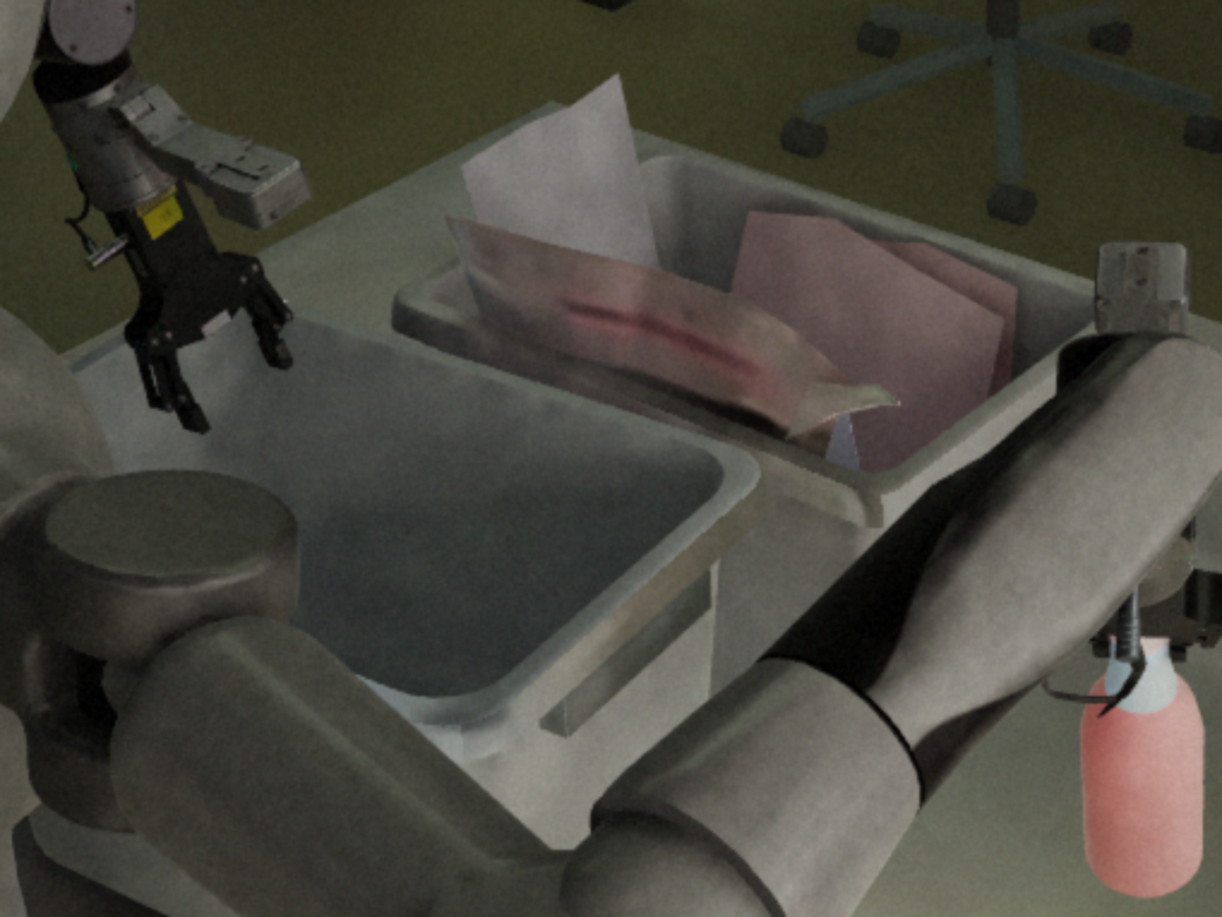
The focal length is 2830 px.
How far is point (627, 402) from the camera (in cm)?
173.7
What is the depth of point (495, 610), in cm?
176.4
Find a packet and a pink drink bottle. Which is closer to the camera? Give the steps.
Packet: pixel (762, 368), depth ≈ 167.2 cm
Pink drink bottle: pixel (1146, 841), depth ≈ 143.7 cm
Comparison: 143.7 < 167.2
Closer: pink drink bottle
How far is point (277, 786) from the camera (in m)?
1.028
